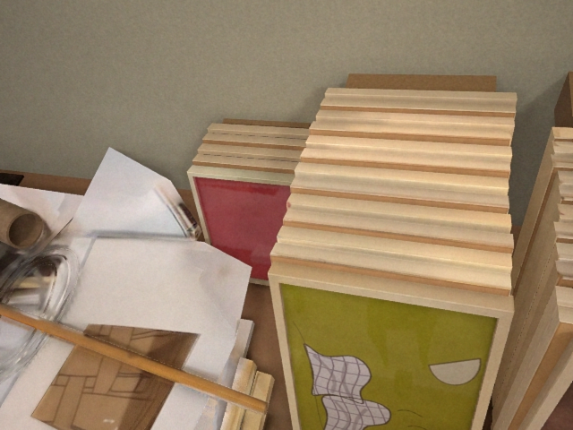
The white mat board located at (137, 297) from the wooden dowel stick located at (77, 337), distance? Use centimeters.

9.0

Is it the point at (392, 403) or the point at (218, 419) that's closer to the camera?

point at (392, 403)

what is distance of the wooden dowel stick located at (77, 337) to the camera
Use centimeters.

62.4

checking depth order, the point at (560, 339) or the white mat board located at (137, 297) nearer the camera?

point at (560, 339)

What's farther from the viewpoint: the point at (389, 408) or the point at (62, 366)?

point at (62, 366)

